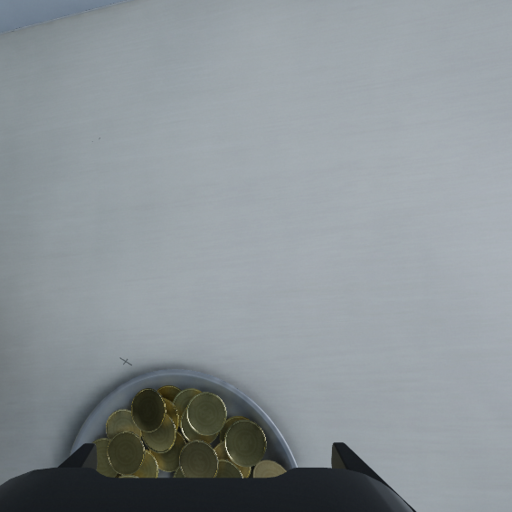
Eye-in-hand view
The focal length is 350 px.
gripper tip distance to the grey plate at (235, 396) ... 16.4 cm
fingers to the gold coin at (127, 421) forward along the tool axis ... 15.9 cm
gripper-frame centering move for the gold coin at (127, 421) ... Left 8.0 cm, down 11.5 cm
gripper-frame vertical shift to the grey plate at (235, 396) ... Down 7.9 cm
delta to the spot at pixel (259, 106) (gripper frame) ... Right 3.8 cm, up 16.1 cm, forward 23.9 cm
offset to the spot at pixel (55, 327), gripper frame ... Left 15.9 cm, down 5.1 cm, forward 20.6 cm
